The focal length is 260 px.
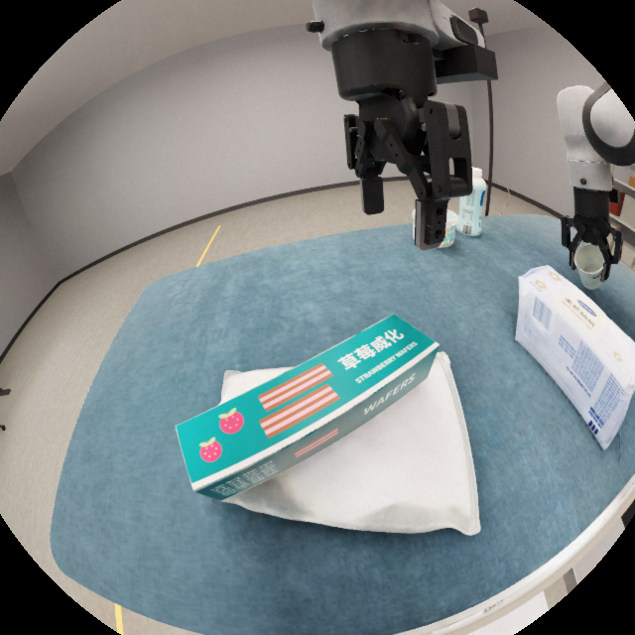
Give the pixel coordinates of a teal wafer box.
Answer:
(292, 409)

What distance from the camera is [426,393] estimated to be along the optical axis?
22.8 cm

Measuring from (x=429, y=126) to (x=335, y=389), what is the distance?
7.12 inches

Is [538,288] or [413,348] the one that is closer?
[413,348]

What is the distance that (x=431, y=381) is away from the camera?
9.47 inches

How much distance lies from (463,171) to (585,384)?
0.293 meters

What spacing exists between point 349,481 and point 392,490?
3.5 cm

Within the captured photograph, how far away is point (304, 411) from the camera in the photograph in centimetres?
16.7

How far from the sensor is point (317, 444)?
0.173m

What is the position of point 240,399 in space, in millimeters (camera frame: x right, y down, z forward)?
(-57, 61, 179)

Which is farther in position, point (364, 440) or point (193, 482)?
point (364, 440)

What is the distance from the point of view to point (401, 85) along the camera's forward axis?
10.7 centimetres

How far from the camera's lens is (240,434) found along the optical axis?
0.512 feet

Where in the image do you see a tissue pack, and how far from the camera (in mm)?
(571,349), 206 mm

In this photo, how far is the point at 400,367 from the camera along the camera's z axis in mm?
187

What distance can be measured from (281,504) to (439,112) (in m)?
0.288

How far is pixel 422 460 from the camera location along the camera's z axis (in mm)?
178

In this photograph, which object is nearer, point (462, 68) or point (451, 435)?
point (462, 68)

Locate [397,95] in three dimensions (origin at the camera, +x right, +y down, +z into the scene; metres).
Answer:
(0.052, -0.144, 0.118)
